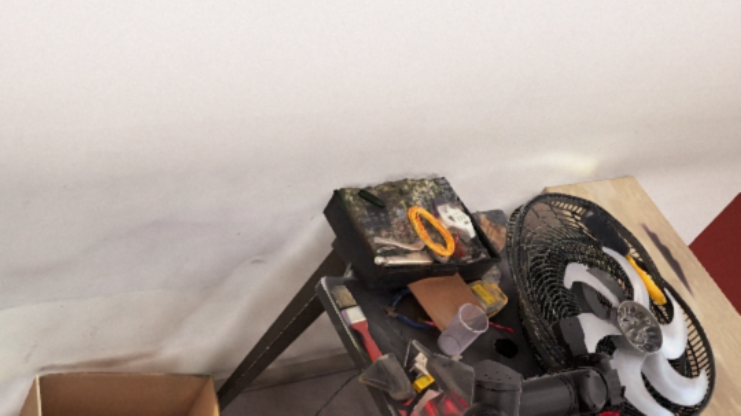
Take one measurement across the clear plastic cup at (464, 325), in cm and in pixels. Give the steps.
Actual size ≈ 11.6 cm
Edges: (441, 349), (481, 309)
Apparent size = √((481 - 441)² + (349 - 309)²) = 57 px
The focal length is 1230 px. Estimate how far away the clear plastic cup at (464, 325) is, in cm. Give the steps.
Distance = focal length × actual size / apparent size = 1230 × 11.6 / 57 = 250.3 cm
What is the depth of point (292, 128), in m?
2.30
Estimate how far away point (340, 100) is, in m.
2.30
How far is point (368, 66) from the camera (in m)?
2.25
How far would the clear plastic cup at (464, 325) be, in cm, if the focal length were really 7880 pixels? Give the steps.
Distance = focal length × actual size / apparent size = 7880 × 11.6 / 57 = 1603.6 cm
